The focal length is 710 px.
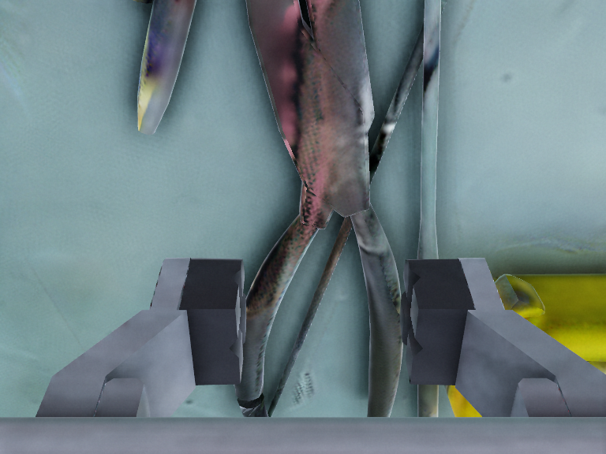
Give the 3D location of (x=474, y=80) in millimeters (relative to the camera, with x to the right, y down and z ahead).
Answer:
(43, -36, 176)

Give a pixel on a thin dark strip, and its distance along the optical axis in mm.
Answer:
[394, 109], 174 mm

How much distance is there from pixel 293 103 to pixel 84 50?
4.9cm

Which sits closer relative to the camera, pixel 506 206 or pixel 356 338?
pixel 506 206

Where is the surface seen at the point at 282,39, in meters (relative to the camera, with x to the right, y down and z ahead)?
(-0.004, -0.041, 0.156)

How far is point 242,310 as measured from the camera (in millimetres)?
135

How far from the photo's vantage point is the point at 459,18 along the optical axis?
0.548ft

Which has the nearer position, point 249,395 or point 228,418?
point 228,418

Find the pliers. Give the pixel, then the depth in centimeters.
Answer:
(306,61), 15.9 centimeters

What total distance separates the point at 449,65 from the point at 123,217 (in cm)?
9.3

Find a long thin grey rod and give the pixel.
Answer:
(430, 244)

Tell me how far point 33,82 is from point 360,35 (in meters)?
0.077

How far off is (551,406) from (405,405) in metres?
0.147

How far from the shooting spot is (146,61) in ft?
0.517

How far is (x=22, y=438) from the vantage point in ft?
0.277

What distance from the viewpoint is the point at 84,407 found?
98mm

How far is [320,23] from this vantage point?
15.5 centimetres

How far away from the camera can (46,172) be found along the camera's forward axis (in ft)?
0.590

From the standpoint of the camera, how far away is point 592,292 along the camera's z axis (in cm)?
20.2
